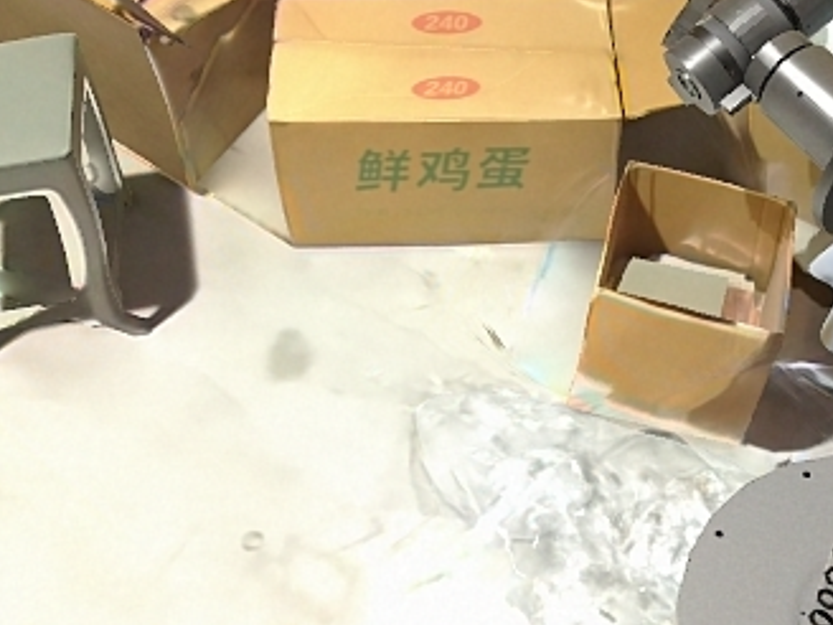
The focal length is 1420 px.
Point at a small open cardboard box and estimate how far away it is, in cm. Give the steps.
Location: (689, 222)
Edges: (661, 429), (720, 180)
Apparent size = √((720 - 661)² + (429 - 180)²) = 256 px
Real size ≈ 42.3 cm
Distance = focal length × real size / apparent size = 1420 × 42.3 / 256 = 234.6 cm
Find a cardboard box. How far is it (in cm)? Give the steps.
Location: (450, 87)
Edges: (269, 125), (675, 107)
Apparent size = √((675 - 269)² + (125 - 107)²) = 406 px
Real size ≈ 68.0 cm
Distance = focal length × real size / apparent size = 1420 × 68.0 / 406 = 237.8 cm
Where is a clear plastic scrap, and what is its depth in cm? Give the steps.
Location: (615, 570)
Edges: (530, 619), (593, 417)
Apparent size = √((593 - 530)² + (619 - 417)²) = 212 px
Real size ≈ 34.7 cm
Distance = focal length × real size / apparent size = 1420 × 34.7 / 212 = 232.4 cm
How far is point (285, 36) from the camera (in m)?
2.487
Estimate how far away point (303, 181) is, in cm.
247.0
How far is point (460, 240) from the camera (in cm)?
260.0
